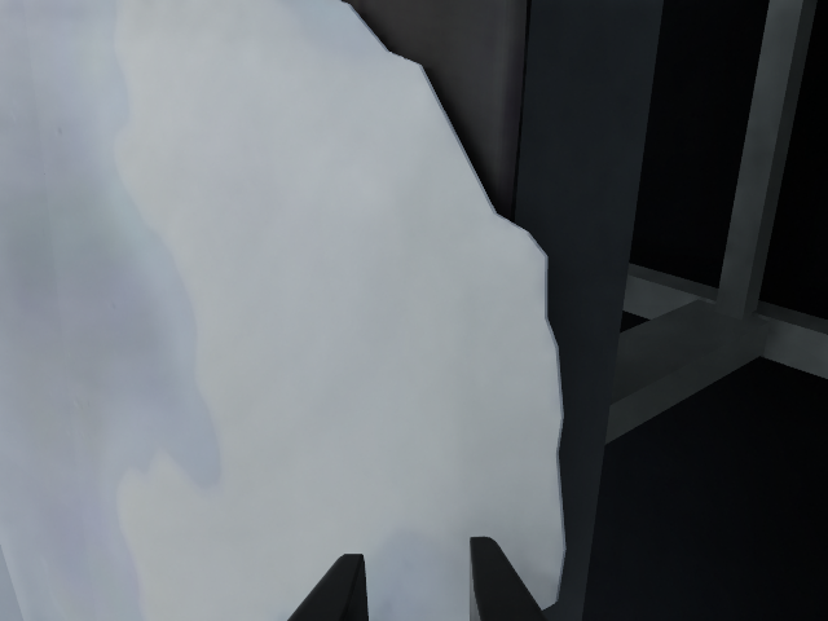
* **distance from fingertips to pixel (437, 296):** 4.2 centimeters
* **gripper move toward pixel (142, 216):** left 7.0 centimeters / up 1.7 centimeters / forward 10.3 centimeters
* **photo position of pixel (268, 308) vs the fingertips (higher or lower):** higher
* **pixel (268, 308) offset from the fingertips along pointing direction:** 6.3 centimeters
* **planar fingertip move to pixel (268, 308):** left 3.2 centimeters / up 1.1 centimeters
